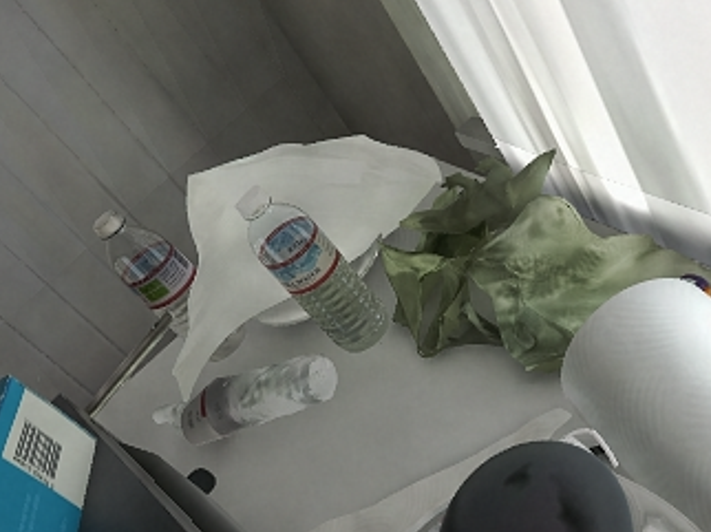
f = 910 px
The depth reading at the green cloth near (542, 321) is 753 mm.
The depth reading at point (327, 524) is 763 mm.
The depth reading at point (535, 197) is 832 mm.
